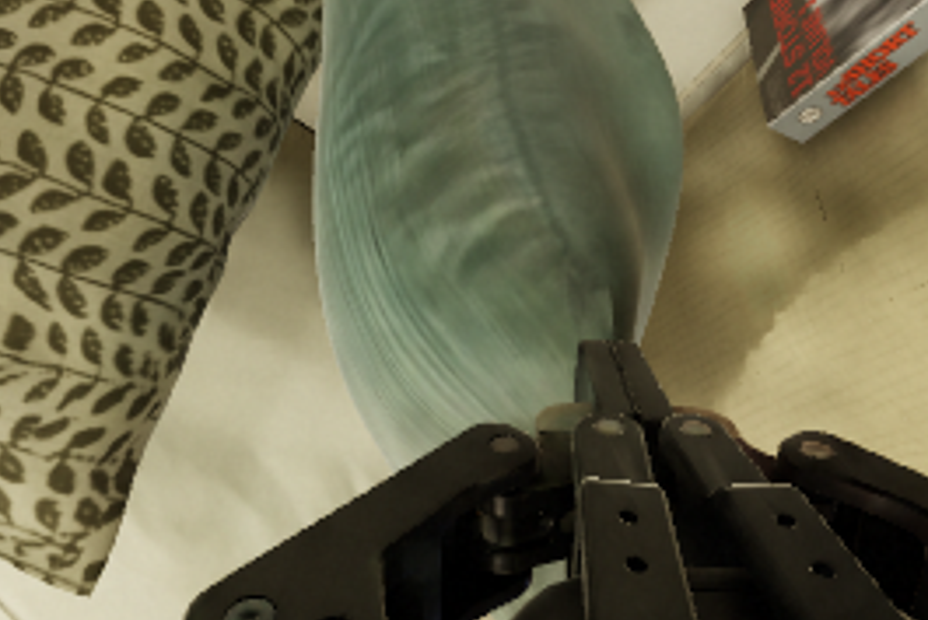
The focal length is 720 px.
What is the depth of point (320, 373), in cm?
55.4
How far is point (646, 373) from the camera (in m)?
0.15
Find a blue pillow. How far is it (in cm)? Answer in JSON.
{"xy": [460, 103], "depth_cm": 24.5}
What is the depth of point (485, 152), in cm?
22.2
